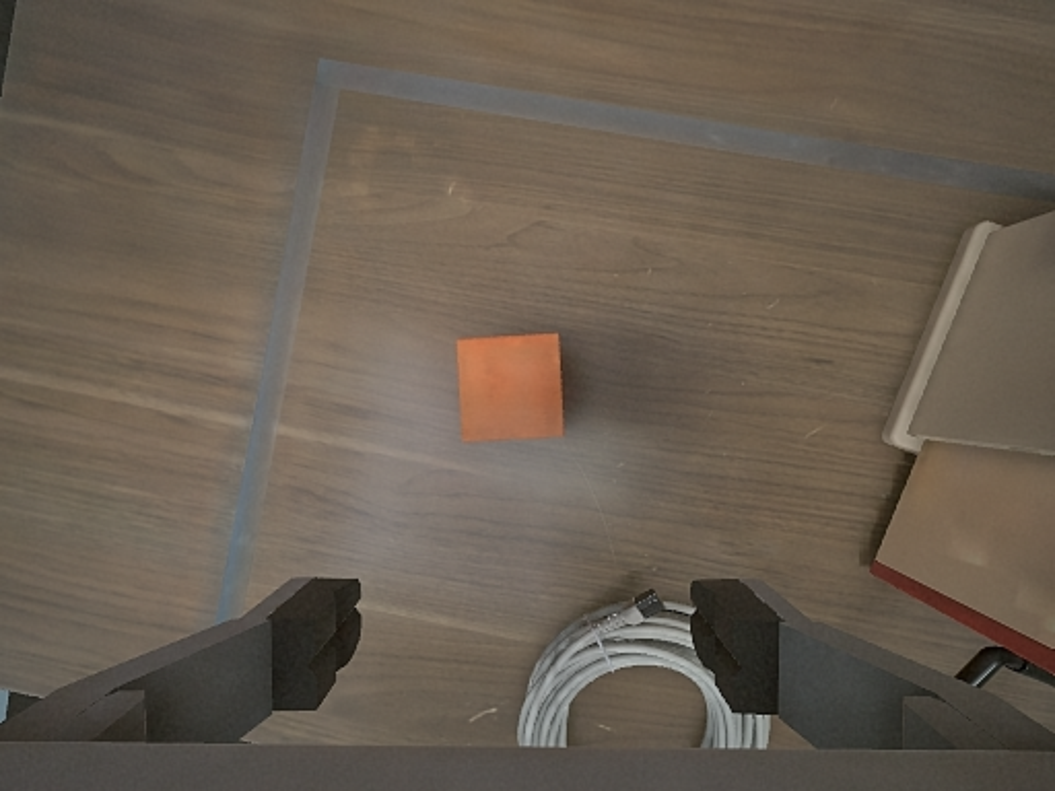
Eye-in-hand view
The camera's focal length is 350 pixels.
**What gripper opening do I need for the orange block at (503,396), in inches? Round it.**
2

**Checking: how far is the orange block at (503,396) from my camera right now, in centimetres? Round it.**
18

